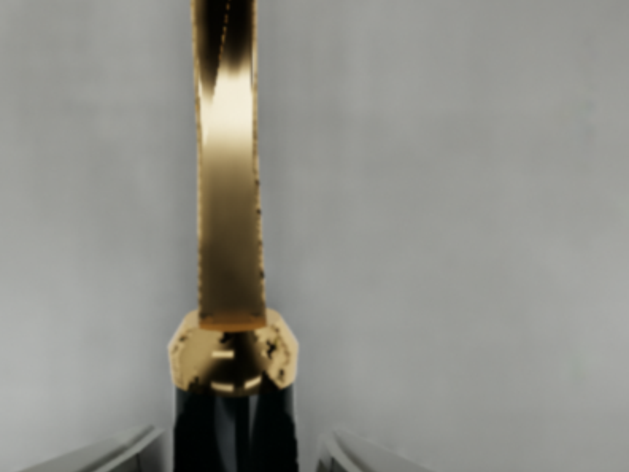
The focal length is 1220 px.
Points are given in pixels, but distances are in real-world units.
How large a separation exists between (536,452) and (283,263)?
0.120 feet

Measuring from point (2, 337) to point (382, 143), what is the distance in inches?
1.82

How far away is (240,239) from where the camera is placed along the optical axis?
0.327ft

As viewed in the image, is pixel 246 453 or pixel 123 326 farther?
pixel 123 326

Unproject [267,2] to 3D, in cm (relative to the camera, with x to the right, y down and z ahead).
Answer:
(-0.5, -2.3, 12.1)

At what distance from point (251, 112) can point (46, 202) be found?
4.0 cm

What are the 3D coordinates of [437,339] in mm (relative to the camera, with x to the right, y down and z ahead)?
(13, 11, 134)

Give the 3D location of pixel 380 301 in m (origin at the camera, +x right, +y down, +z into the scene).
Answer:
(0.007, 0.007, 0.132)

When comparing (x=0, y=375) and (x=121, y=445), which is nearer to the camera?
(x=121, y=445)

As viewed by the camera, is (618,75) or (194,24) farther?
(618,75)

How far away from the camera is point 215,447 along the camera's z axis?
0.104m

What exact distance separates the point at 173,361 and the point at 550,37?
2.02 inches

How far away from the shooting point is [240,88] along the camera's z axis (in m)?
0.094

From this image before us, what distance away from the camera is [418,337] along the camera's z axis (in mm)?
134

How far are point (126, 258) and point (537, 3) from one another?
1.98 inches

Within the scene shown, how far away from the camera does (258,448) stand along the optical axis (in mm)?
105

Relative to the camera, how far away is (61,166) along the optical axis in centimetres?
12.6

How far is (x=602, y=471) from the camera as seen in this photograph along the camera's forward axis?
14.0 cm

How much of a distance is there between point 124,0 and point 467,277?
4.7 cm

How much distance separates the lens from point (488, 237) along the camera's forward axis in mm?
130

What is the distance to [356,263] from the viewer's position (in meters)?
0.131
